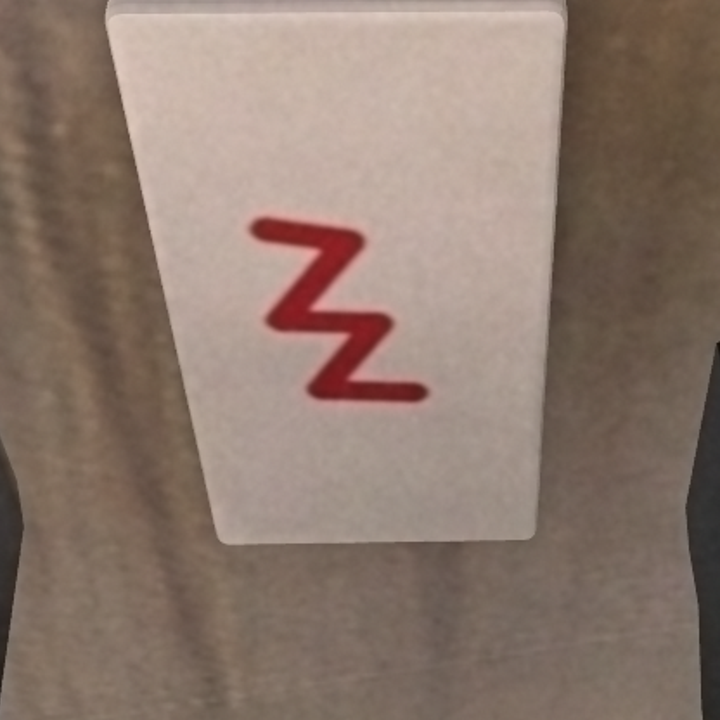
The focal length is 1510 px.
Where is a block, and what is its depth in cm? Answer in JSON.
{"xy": [369, 246], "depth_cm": 10.8}
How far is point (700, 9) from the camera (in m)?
0.132
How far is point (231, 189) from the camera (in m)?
0.104
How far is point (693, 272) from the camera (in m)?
0.156
